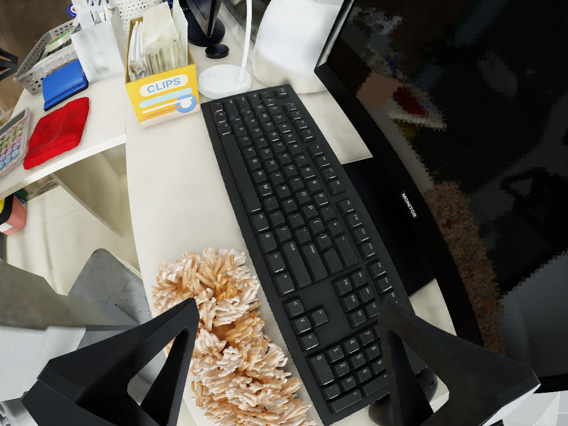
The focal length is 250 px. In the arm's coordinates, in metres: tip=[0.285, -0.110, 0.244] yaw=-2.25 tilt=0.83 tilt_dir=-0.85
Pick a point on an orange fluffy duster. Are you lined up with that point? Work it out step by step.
Orange fluffy duster: at (216, 289)
Spot straight below the gripper: (262, 314)
Error right in the image: about -0.046 m
Error up in the image: about 0.019 m
Image right, in the arm's axes = (cos(yaw), sin(yaw)) = (cos(-2.25), sin(-2.25)) = (-0.628, -0.778)
Image up, in the arm's axes = (-sin(yaw), cos(yaw)) = (0.778, -0.628)
Move = error right * image right + error up * image up = -0.046 * (-0.628, -0.778) + 0.019 * (0.778, -0.628) = (0.044, 0.024) m
Goal = tip + move = (0.285, -0.110) + (0.044, 0.024) = (0.329, -0.086) m
Distance to move = sqrt(0.044^2 + 0.024^2) = 0.050 m
Lined up (within 0.02 m)? 0.050 >= 0.02, so no
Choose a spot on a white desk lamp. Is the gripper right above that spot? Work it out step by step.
White desk lamp: at (234, 76)
Spot straight below the gripper: (262, 314)
Error right in the image: about -0.074 m
Error up in the image: about 0.367 m
Image right, in the arm's axes = (cos(yaw), sin(yaw)) = (cos(-2.25), sin(-2.25)) = (-0.628, -0.778)
Image up, in the arm's axes = (-sin(yaw), cos(yaw)) = (0.778, -0.628)
Move = error right * image right + error up * image up = -0.074 * (-0.628, -0.778) + 0.367 * (0.778, -0.628) = (0.332, -0.173) m
Goal = tip + move = (0.285, -0.110) + (0.332, -0.173) = (0.617, -0.283) m
Distance to move = sqrt(0.332^2 + (-0.173)^2) = 0.374 m
Lined up (within 0.02 m)? 0.374 >= 0.02, so no
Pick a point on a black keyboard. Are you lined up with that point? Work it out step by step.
Black keyboard: at (262, 136)
Spot straight below the gripper: (262, 314)
Error right in the image: about -0.016 m
Error up in the image: about 0.220 m
Image right, in the arm's axes = (cos(yaw), sin(yaw)) = (cos(-2.25), sin(-2.25)) = (-0.628, -0.778)
Image up, in the arm's axes = (-sin(yaw), cos(yaw)) = (0.778, -0.628)
Move = error right * image right + error up * image up = -0.016 * (-0.628, -0.778) + 0.220 * (0.778, -0.628) = (0.181, -0.126) m
Goal = tip + move = (0.285, -0.110) + (0.181, -0.126) = (0.466, -0.236) m
Distance to move = sqrt(0.181^2 + (-0.126)^2) = 0.221 m
Lined up (within 0.02 m)? 0.221 >= 0.02, so no
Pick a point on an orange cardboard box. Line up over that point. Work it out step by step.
Orange cardboard box: at (173, 90)
Spot straight below the gripper: (262, 314)
Error right in the image: about -0.148 m
Error up in the image: about 0.270 m
Image right, in the arm's axes = (cos(yaw), sin(yaw)) = (cos(-2.25), sin(-2.25)) = (-0.628, -0.778)
Image up, in the arm's axes = (-sin(yaw), cos(yaw)) = (0.778, -0.628)
Move = error right * image right + error up * image up = -0.148 * (-0.628, -0.778) + 0.270 * (0.778, -0.628) = (0.303, -0.054) m
Goal = tip + move = (0.285, -0.110) + (0.303, -0.054) = (0.588, -0.164) m
Distance to move = sqrt(0.303^2 + (-0.054)^2) = 0.308 m
Lined up before the move (within 0.02 m)? 0.308 >= 0.02, so no
